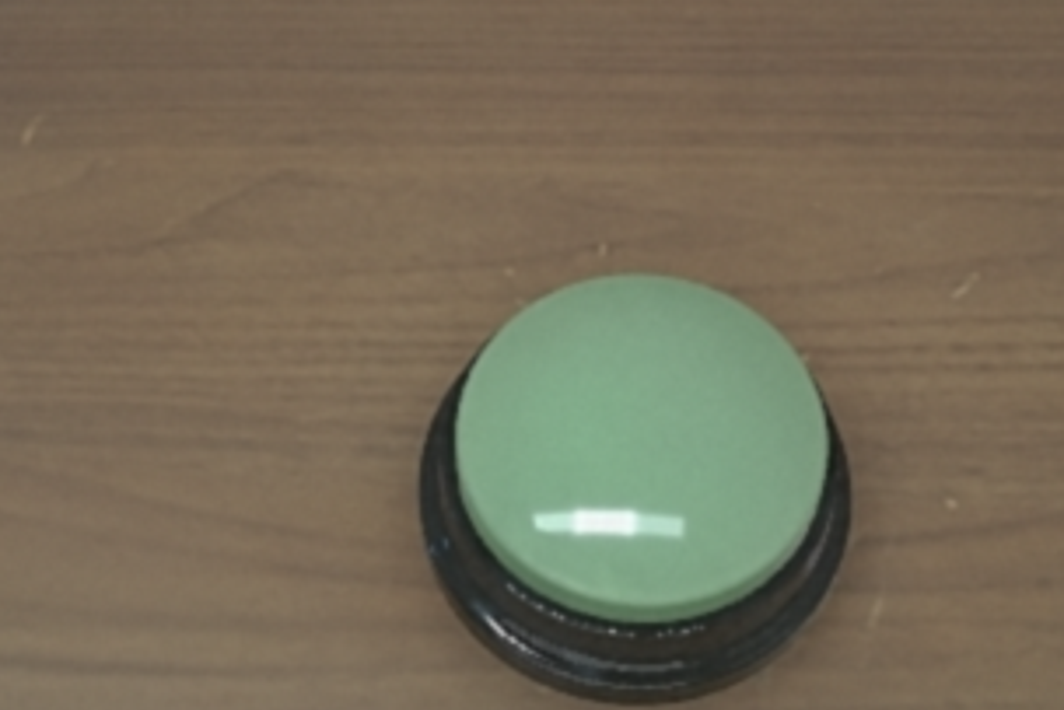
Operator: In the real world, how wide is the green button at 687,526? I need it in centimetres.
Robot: 8.3 centimetres
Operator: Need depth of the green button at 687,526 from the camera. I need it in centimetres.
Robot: 24.8 centimetres
